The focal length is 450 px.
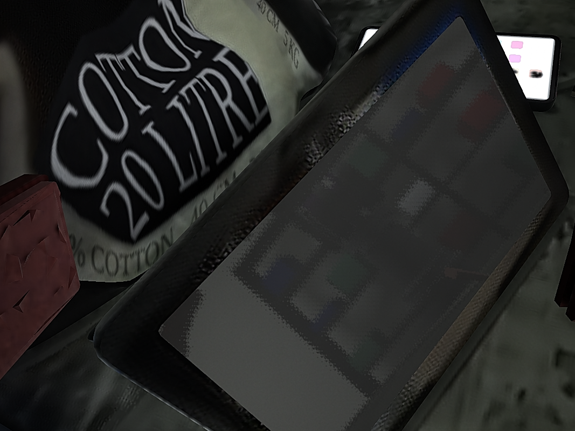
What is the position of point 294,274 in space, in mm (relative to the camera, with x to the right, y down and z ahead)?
(3, 27, 204)

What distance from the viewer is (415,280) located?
235 mm

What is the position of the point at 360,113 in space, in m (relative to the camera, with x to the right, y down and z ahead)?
(0.035, -0.049, 0.212)

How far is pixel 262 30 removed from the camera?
1.127ft

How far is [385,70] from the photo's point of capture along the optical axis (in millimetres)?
216

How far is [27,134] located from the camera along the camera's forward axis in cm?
25.5

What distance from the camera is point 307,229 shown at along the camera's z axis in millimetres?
205

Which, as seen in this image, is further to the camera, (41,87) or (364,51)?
(41,87)

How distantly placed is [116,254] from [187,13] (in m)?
0.18

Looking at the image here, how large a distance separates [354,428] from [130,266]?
0.599ft

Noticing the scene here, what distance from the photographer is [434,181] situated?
234 mm

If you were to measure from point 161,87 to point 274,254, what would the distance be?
0.538 ft

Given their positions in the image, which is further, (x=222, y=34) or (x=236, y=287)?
(x=222, y=34)

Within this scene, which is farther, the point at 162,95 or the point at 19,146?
the point at 162,95

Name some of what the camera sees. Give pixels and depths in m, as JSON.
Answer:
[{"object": "black tablet", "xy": [438, 229], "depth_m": 0.239}]

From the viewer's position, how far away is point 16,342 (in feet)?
0.22

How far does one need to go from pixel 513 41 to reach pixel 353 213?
26.6 cm

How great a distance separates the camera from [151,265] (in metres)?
0.33
